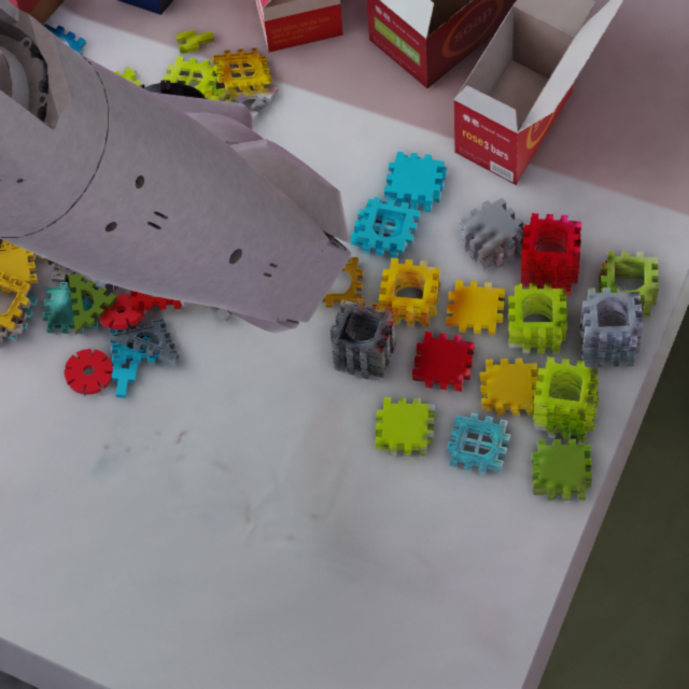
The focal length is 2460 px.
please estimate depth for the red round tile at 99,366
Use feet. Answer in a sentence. The image puts the red round tile at 99,366 at a depth of 7.3 feet.
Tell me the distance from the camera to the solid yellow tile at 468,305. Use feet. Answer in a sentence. From where the picture was taken, the solid yellow tile at 468,305 is about 7.4 feet away.
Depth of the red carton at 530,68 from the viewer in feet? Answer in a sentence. Relative to the camera, the red carton at 530,68 sits at a depth of 7.8 feet.
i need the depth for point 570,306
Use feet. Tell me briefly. The camera sees point 570,306 at a depth of 7.4 feet.
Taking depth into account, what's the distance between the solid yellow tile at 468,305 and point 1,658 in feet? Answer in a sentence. A string stretched from the solid yellow tile at 468,305 to point 1,658 would measure 1.7 feet.
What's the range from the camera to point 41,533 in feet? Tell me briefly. Looking through the camera, point 41,533 is about 7.1 feet away.
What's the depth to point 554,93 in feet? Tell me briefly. The scene depth at point 554,93 is 7.3 feet.
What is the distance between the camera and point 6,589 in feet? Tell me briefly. The depth of point 6,589 is 7.0 feet.
